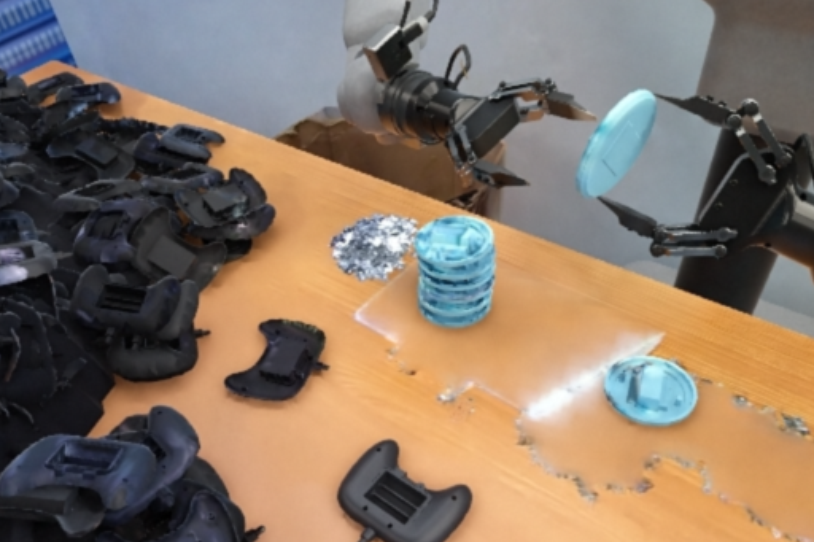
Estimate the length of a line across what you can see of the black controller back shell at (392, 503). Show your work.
Physical span ≈ 11.6 cm
Edge pixels: (346, 475), (448, 538)
Span in pixels = √((448 − 346)² + (538 − 475)²) = 120 px
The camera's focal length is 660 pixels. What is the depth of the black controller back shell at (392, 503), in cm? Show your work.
Distance = focal length × physical span / span in pixels = 660 × 11.6 / 120 = 63.8 cm
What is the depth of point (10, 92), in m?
1.240
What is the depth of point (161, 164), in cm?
107.8
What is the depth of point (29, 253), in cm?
78.3
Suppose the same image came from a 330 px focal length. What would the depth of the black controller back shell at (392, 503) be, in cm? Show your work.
Distance = focal length × physical span / span in pixels = 330 × 11.6 / 120 = 31.9 cm
